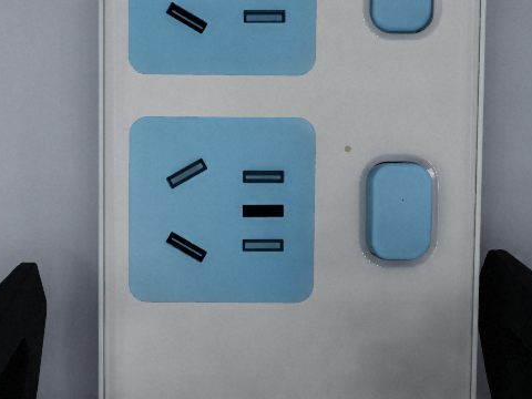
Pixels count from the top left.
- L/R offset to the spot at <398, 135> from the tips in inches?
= 1.0 right
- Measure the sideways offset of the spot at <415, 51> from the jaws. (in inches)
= 1.1 right
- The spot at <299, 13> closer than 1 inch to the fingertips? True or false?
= false
